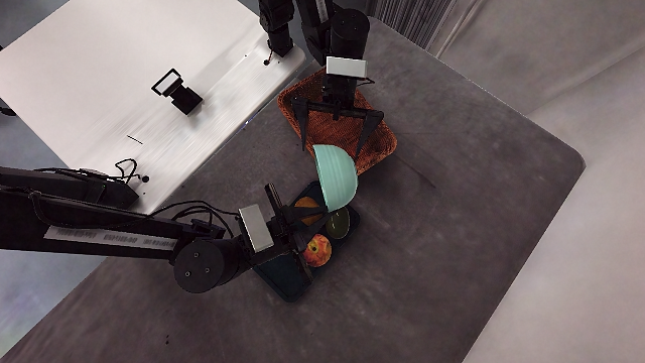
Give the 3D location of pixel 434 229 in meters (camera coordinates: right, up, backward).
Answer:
(0.281, -0.120, -0.536)

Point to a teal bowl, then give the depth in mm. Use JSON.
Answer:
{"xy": [339, 183], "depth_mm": 318}

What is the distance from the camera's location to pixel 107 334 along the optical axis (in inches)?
19.39

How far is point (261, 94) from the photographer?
631mm

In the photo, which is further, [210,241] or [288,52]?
[288,52]

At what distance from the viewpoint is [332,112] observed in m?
0.399

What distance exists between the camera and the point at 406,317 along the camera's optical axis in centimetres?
49.2

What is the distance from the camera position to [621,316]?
1.037 feet

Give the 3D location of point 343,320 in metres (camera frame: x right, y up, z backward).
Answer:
(0.047, -0.318, -0.492)

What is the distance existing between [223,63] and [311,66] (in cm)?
26.9

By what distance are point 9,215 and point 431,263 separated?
0.661 m

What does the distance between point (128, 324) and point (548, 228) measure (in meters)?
1.031

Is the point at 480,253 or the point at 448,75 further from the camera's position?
the point at 448,75

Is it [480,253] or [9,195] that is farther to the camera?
[480,253]

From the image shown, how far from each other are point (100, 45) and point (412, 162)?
3.265 ft

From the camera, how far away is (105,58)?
2.121 feet

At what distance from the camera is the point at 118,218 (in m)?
0.259

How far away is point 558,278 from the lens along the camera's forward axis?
1.396ft
